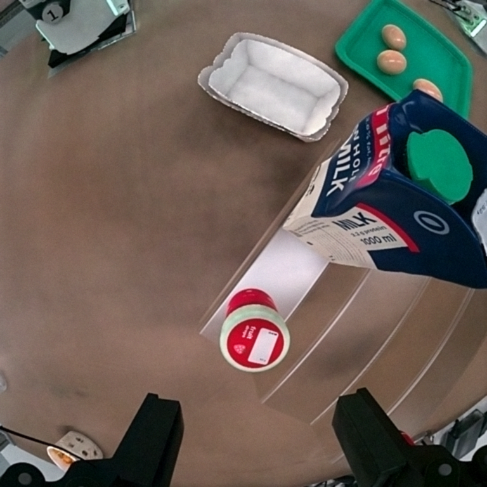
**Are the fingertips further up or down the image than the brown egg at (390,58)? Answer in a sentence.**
The fingertips are further down in the image.

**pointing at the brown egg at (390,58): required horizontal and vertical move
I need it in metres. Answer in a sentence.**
Move 0.212 meters to the right and 0.345 meters up to align with the brown egg at (390,58).

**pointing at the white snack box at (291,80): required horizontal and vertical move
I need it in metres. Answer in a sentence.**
Move 0.058 meters to the right and 0.290 meters up to align with the white snack box at (291,80).

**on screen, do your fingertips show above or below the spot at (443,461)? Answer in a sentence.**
In the image, the fingertips are above the spot at (443,461).

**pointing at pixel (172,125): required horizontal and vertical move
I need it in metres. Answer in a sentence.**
Move 0.100 meters to the left and 0.222 meters up to align with pixel (172,125).

